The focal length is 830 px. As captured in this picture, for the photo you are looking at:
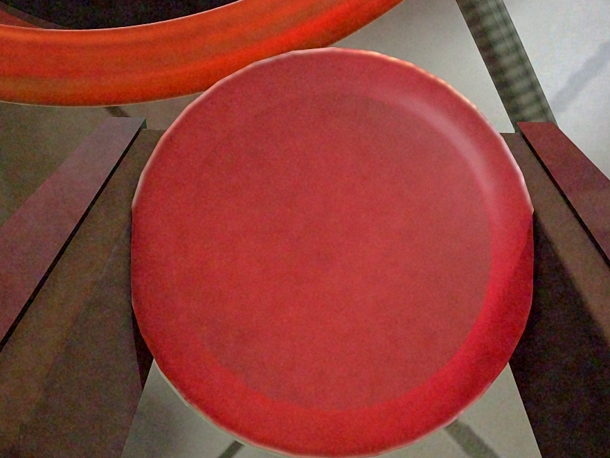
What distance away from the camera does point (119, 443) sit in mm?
59

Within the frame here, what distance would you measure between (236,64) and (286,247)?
20.1cm

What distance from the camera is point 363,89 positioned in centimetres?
6.2

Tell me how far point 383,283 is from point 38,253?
2.4cm

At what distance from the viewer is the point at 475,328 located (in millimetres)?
61

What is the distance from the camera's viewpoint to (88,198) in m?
0.064

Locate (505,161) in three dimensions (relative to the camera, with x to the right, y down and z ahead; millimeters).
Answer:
(15, -5, 62)

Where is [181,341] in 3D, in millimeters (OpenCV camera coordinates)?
(-9, 8, 61)

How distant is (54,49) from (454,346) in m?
0.221

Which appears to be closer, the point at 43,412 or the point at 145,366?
the point at 43,412

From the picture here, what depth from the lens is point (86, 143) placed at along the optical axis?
0.075 m

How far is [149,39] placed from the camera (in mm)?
254

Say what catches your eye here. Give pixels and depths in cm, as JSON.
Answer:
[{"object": "grey shower hose", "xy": [485, 29], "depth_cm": 24.3}]

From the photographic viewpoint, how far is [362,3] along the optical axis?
10.03 inches

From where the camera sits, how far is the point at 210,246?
61 mm

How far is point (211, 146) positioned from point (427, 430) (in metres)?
0.027

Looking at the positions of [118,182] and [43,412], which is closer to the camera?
[43,412]
